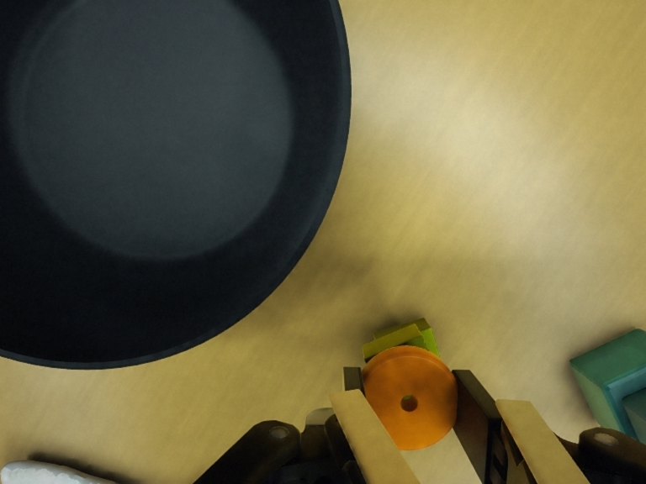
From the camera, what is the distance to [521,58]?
185 millimetres

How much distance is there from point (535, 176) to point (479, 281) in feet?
0.179

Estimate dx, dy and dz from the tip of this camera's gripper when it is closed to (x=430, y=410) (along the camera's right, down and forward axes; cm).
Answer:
(0.8, 0.3, -1.0)

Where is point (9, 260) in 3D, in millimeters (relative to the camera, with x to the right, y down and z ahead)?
(-127, 8, 169)

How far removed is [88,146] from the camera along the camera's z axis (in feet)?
0.622

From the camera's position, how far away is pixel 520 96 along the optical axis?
0.615 ft

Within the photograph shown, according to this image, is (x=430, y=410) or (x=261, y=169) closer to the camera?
(x=430, y=410)

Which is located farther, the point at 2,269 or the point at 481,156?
the point at 481,156

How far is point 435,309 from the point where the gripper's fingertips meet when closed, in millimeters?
53

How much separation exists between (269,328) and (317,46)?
0.127m

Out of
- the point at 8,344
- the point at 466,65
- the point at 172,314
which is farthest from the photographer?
the point at 466,65

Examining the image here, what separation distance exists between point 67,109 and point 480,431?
20.9 centimetres

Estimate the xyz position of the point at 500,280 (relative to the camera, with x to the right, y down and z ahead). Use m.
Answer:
(0.085, 0.018, 0.199)

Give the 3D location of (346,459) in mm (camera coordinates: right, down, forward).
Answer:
(5, 51, 99)

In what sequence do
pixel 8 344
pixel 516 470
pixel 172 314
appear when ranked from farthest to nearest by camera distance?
pixel 172 314
pixel 8 344
pixel 516 470

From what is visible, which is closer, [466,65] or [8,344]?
[8,344]

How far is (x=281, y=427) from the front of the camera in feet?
0.367

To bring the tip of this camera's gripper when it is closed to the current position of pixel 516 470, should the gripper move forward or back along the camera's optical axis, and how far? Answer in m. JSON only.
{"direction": "back", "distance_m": 0.063}

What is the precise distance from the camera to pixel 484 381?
0.207 m

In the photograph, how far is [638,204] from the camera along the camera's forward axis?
0.634 ft

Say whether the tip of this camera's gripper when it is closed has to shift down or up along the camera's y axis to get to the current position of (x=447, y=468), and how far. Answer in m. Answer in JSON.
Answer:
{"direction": "down", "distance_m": 0.058}

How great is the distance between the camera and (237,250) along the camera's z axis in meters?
0.188

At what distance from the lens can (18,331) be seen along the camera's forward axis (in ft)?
0.474

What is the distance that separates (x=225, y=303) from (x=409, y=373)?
2.80 inches

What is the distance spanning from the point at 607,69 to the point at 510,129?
0.160 feet

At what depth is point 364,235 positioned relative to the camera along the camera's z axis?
19.8cm

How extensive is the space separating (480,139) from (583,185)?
2.06 inches
